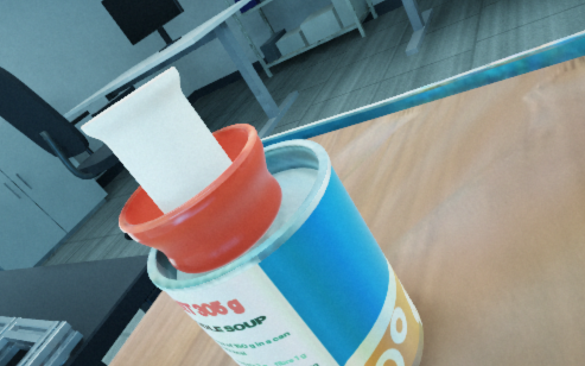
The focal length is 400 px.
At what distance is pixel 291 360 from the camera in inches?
4.54

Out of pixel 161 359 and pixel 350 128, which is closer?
pixel 161 359

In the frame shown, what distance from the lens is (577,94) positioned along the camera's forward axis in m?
0.208

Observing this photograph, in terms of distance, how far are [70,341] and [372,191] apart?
26.7 cm

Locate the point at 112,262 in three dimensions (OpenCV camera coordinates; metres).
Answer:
(-0.191, 0.084, 0.430)

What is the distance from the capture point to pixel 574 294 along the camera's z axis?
0.430 feet

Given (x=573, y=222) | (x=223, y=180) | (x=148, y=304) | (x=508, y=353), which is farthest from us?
(x=148, y=304)

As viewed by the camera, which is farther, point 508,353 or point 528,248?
point 528,248

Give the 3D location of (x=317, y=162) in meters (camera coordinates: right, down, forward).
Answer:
(0.008, -0.007, 0.132)

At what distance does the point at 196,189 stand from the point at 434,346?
0.100m

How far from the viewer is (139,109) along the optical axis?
98 mm

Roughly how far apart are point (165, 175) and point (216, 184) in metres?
0.016

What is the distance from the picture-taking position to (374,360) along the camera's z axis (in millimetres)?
124

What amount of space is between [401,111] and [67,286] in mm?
392

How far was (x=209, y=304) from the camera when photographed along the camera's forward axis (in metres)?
0.106

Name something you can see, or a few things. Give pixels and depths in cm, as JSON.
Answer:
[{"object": "white cylinder", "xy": [184, 147], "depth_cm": 10.6}, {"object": "red cup", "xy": [205, 218], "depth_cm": 10.1}]

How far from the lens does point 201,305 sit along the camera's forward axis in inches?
4.22

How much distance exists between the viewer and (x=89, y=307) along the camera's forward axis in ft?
1.222
